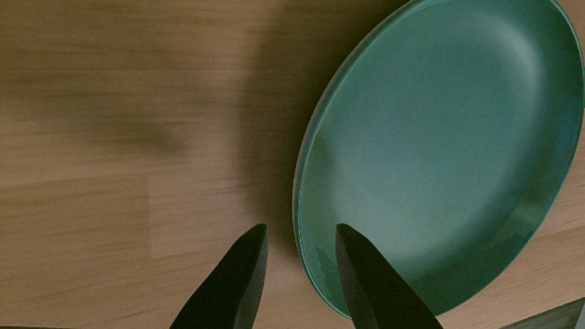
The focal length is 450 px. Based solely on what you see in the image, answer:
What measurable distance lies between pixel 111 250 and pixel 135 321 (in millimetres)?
41

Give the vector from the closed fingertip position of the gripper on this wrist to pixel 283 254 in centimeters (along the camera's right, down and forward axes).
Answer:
(-0.8, 1.8, 5.5)

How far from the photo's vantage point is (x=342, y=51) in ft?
0.67

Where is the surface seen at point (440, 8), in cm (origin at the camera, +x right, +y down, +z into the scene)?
(6.8, -7.2, 20.6)

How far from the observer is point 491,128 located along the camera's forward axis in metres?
0.26

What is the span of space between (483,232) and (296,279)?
13.0cm

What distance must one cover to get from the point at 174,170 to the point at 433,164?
5.68 inches

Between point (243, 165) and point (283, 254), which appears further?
point (283, 254)

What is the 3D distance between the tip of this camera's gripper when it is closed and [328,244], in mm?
58

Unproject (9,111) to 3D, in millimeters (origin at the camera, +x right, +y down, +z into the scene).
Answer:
(-98, -18, 155)

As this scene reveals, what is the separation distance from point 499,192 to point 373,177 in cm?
10.2

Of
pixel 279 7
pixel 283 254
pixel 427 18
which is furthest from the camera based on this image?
pixel 283 254

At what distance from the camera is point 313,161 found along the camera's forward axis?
20.8 cm

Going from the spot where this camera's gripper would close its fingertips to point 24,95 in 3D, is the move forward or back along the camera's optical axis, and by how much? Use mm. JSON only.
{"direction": "back", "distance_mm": 24}

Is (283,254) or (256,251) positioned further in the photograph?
(283,254)

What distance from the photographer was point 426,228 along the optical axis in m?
0.27

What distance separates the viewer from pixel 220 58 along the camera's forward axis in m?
0.18

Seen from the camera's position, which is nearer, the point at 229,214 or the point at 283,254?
the point at 229,214

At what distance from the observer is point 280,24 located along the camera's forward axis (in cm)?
18.7

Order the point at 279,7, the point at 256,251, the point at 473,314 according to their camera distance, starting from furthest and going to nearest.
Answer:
the point at 473,314, the point at 279,7, the point at 256,251

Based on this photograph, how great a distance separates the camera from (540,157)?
0.28 meters

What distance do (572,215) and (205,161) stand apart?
0.30m

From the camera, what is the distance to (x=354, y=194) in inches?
9.18

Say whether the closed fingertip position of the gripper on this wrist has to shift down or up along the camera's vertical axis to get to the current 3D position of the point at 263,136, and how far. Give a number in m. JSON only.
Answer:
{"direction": "up", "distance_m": 0.041}

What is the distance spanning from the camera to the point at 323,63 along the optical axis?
0.665 feet

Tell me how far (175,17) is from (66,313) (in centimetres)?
13.2

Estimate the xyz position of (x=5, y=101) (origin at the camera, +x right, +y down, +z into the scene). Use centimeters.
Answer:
(-9.8, -2.1, 15.3)
